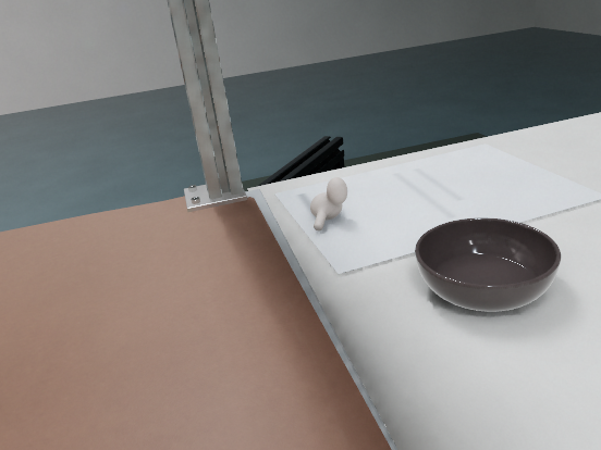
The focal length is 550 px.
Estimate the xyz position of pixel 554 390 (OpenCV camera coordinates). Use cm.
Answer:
(15.7, 10.3, 33.7)

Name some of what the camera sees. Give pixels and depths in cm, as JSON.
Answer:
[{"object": "bowl", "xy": [489, 266], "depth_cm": 46.0}]

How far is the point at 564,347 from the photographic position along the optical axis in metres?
0.370

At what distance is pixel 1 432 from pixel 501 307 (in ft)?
1.124

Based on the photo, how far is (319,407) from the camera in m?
0.334

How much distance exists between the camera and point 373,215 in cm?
58.0

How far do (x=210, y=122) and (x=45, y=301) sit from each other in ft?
0.828

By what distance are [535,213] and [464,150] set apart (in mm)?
202

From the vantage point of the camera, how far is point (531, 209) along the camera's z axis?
549mm

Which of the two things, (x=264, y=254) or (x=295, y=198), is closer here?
(x=264, y=254)

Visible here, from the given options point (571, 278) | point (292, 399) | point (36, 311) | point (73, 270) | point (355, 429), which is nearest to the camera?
point (355, 429)

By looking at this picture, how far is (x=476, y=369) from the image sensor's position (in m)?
0.362

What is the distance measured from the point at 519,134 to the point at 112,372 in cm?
62.2

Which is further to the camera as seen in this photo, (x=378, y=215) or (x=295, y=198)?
(x=295, y=198)

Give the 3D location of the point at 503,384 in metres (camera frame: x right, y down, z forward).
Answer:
(0.129, 0.102, 0.347)

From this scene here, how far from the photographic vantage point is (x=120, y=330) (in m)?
0.431

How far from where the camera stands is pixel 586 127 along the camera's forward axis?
0.753m

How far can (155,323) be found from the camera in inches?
17.12
